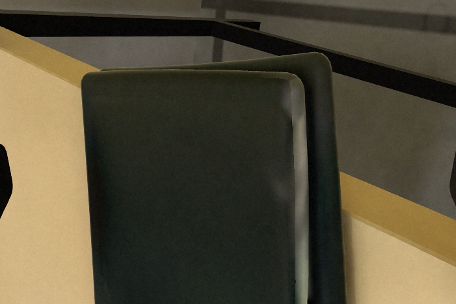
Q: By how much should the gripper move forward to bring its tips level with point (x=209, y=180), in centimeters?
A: 3.1
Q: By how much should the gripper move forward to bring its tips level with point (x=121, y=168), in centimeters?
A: 5.3
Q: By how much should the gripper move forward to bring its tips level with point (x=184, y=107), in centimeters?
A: 3.9
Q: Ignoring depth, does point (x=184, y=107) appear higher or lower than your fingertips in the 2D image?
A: higher
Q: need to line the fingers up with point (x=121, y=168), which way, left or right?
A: left
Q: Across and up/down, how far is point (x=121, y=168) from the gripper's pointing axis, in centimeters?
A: 3.6 to the left and 2.5 down
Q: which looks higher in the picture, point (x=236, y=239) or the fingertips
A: the fingertips
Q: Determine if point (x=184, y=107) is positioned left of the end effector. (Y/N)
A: Y
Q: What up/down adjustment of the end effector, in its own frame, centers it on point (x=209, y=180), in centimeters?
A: 1.8 down
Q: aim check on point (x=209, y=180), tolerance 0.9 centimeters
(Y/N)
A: N
